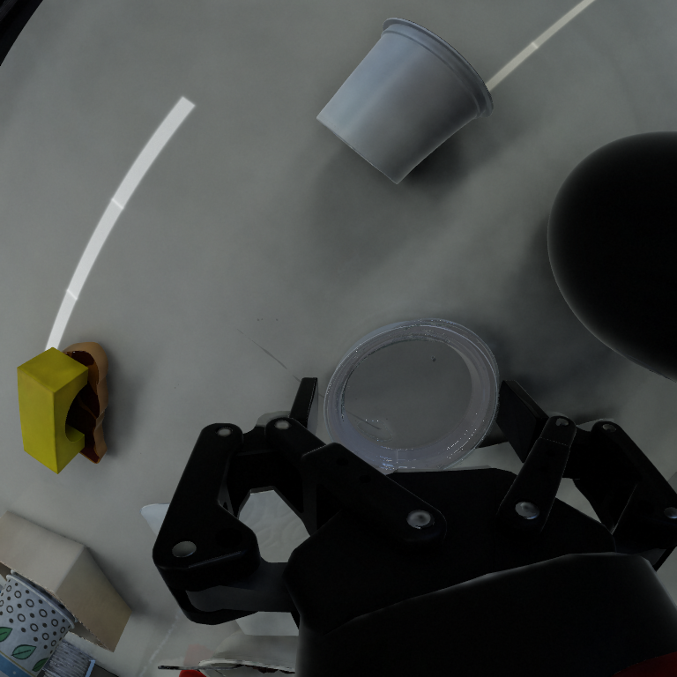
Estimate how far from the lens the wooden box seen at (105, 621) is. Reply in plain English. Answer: Approximately 22.4 cm.
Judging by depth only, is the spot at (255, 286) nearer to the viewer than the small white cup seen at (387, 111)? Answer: No
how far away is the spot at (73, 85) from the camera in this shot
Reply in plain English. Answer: I'd say 11.6 cm.
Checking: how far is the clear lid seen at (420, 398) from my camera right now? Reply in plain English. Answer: Somewhere near 16.3 cm.
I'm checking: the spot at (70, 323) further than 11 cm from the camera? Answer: Yes
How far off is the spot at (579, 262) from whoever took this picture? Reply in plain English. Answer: Around 9.4 cm.
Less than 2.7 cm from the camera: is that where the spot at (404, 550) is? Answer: No
